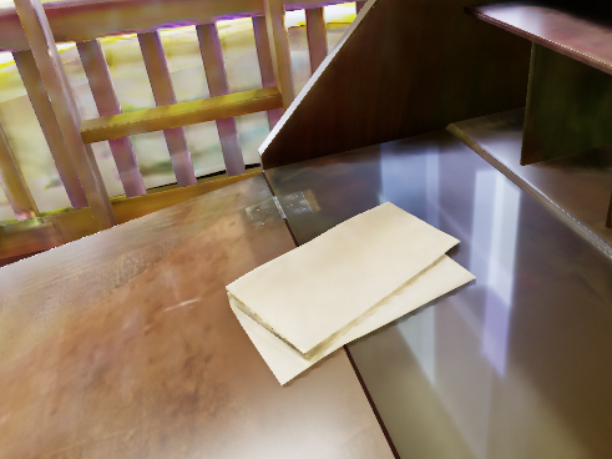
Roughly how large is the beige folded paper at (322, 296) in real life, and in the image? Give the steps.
True size ≈ 18.1 cm
Opposite edges: (249, 337), (441, 231)
Size in pixels = √((441 − 249)² + (337 − 231)²) = 219 px
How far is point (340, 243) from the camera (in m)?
0.465
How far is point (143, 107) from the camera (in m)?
1.076
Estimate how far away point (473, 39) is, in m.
0.612
